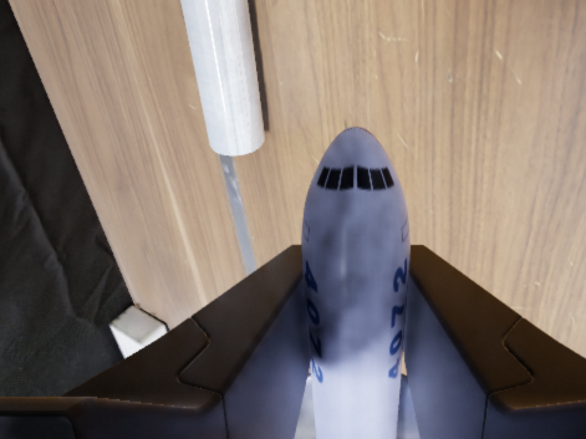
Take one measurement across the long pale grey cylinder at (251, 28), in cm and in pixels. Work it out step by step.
Real size ≈ 8.4 cm
Endpoints: (187, 34), (309, 23)
Apparent size = √((309 - 187)² + (34 - 23)²) = 122 px
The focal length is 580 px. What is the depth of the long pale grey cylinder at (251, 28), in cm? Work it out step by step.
Distance from the camera = focal length × real size / apparent size = 580 × 8.4 / 122 = 39.9 cm
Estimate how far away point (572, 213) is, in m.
0.359
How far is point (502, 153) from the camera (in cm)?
36.3
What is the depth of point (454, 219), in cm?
41.6
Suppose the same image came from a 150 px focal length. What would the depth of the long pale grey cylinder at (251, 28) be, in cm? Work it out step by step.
Distance from the camera = focal length × real size / apparent size = 150 × 8.4 / 122 = 10.3 cm
